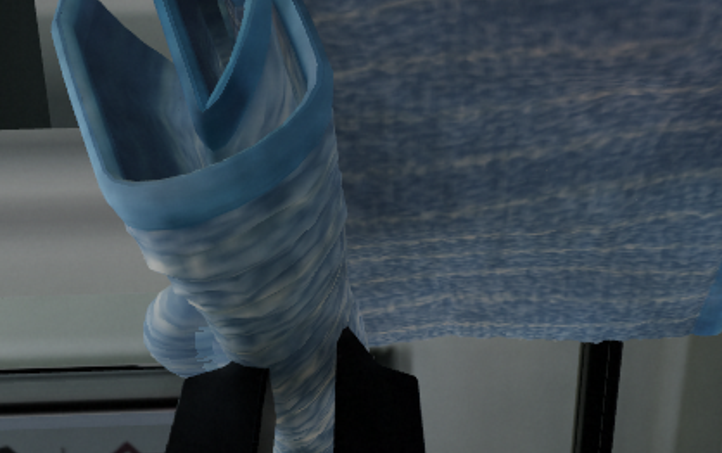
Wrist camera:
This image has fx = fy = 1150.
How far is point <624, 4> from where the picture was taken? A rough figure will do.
15 centimetres

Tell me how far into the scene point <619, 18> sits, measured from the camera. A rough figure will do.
15 centimetres

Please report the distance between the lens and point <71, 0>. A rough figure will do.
15 centimetres

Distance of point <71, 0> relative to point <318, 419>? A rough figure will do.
8 centimetres

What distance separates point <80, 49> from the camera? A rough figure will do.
15 centimetres

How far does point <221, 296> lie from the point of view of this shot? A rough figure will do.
15 centimetres

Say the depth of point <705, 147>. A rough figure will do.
19 centimetres

